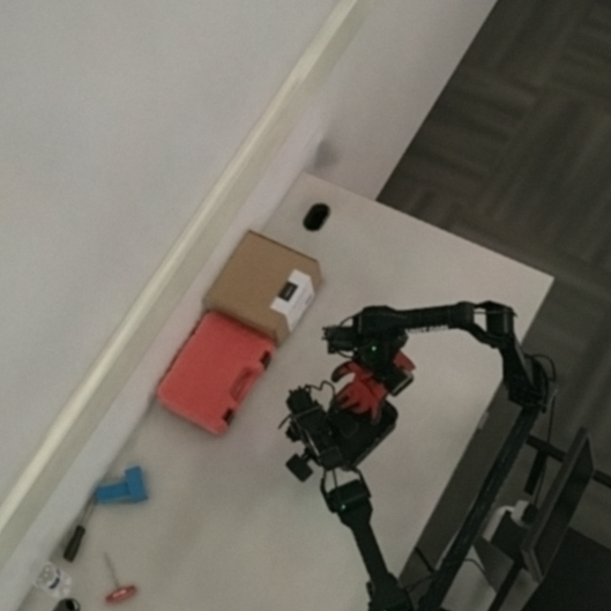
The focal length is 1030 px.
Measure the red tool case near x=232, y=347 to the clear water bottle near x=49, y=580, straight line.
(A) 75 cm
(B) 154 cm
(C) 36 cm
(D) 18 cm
(A)
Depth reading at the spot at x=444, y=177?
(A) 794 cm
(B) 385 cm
(B)
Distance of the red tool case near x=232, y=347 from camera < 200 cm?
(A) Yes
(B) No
(B)
